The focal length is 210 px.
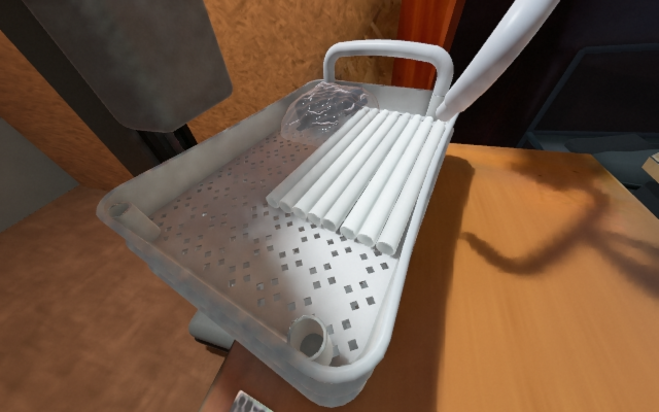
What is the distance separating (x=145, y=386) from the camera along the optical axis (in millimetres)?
777

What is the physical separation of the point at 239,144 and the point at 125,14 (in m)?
0.16

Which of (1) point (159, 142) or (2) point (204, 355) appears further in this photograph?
(2) point (204, 355)

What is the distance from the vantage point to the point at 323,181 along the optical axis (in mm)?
234

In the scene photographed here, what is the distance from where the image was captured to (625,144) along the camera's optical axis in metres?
0.45

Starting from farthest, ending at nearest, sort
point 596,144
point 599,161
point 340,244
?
point 596,144
point 599,161
point 340,244

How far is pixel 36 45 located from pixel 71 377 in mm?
1196

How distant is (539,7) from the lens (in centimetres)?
12.2

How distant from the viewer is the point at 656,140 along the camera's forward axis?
0.49 metres

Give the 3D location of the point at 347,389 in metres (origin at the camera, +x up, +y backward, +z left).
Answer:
(-0.110, -0.125, -0.011)

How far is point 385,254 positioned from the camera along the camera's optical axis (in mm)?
185

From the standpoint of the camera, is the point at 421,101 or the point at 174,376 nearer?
the point at 421,101

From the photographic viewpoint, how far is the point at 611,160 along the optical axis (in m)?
0.40

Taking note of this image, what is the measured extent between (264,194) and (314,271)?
0.11 metres

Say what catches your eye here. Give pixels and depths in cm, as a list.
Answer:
- white pole (380,133): 30.4 cm
- pale curved tube (416,50): 30.6 cm
- white tray (304,333): 13.1 cm

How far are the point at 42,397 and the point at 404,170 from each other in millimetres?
1467

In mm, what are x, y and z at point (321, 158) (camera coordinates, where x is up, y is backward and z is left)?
(63, -277, 10)

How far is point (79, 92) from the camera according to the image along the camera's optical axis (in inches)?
12.13
